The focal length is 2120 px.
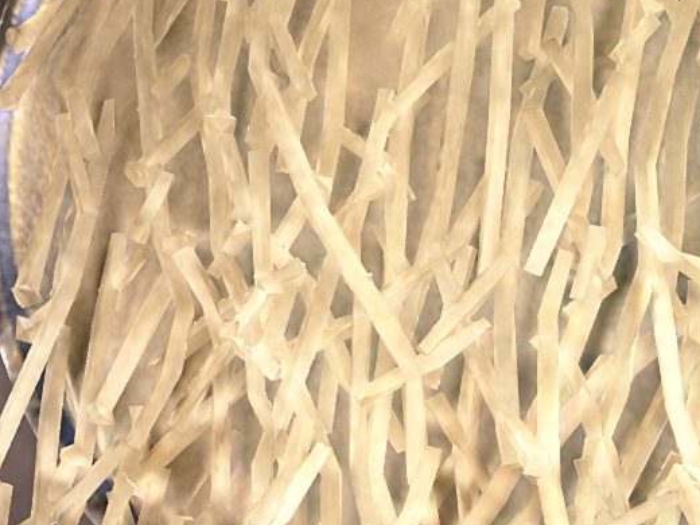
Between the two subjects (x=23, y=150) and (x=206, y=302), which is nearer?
(x=206, y=302)

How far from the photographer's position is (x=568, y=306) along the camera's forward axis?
0.225 metres

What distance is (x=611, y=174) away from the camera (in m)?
0.228

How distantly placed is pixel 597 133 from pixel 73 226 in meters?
0.061

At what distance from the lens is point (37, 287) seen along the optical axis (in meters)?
0.243

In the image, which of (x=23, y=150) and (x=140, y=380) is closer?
(x=140, y=380)

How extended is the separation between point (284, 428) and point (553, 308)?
0.031 metres

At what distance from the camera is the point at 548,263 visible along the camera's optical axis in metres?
0.231

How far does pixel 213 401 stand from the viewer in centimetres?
22.7

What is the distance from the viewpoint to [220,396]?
0.746ft

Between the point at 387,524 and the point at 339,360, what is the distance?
0.018 m

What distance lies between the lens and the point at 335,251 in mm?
228

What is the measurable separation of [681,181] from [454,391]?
0.110 ft

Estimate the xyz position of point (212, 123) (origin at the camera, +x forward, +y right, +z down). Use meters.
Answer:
(0.234, -0.015, -0.015)

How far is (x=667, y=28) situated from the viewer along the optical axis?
239 millimetres

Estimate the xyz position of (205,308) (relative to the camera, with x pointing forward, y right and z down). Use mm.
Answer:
(229, -16, 5)

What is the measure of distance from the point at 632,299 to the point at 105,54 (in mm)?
70

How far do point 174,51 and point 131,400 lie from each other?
0.138 ft

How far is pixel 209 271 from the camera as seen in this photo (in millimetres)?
230

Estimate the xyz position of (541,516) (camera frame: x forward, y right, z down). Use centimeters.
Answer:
(22.1, 2.0, 2.6)
